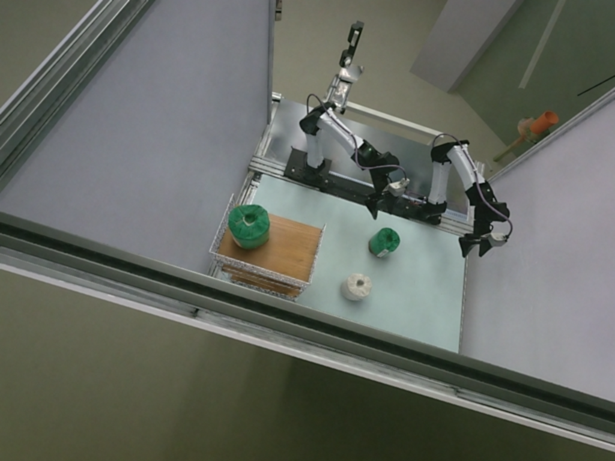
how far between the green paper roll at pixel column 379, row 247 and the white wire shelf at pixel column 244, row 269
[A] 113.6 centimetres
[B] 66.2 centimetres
[B]
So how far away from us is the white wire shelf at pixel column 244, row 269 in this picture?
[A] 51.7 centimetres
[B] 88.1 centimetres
[B]
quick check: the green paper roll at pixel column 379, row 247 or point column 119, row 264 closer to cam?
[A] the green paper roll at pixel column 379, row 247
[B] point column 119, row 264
[B]
